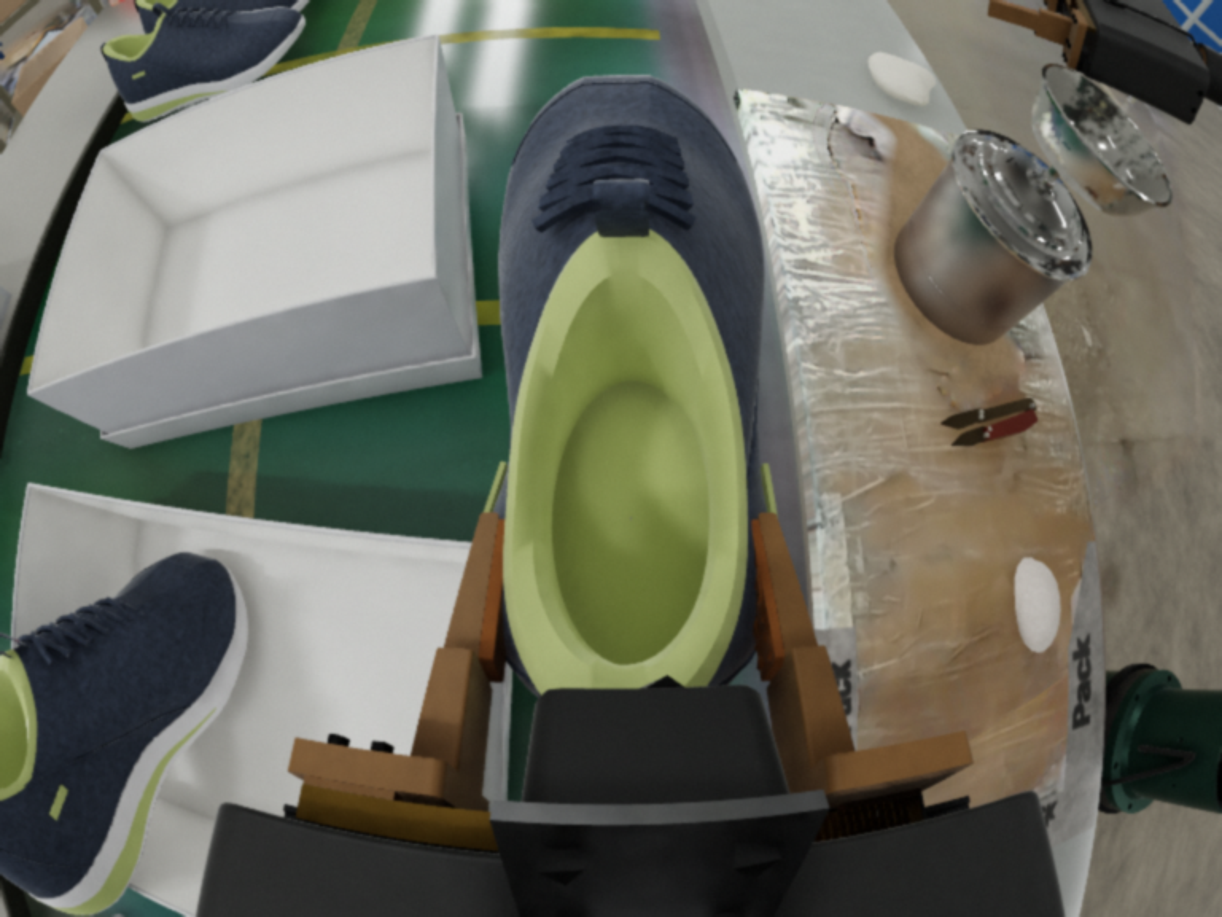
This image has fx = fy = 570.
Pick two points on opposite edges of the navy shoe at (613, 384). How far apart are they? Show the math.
Actual size ≈ 6.2 cm
Edges: (507, 390), (758, 378)
Apparent size = √((758 − 507)² + (390 − 378)²) = 251 px
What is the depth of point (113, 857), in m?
0.156
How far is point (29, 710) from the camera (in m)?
0.144
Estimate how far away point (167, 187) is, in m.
0.349
